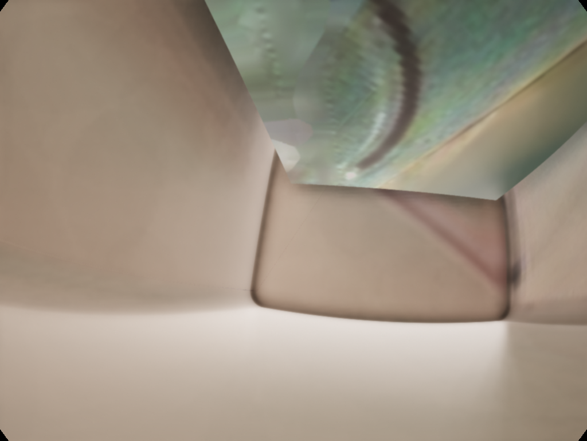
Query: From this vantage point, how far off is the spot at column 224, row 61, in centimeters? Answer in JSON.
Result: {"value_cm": 9.5}
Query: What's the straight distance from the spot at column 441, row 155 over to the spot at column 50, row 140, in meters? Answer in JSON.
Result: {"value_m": 0.134}
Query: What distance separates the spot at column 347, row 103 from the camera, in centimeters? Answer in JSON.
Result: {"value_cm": 7.9}
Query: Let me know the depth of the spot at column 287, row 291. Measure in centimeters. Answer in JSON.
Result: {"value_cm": 15.1}
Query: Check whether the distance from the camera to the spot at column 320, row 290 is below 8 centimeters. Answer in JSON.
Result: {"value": false}
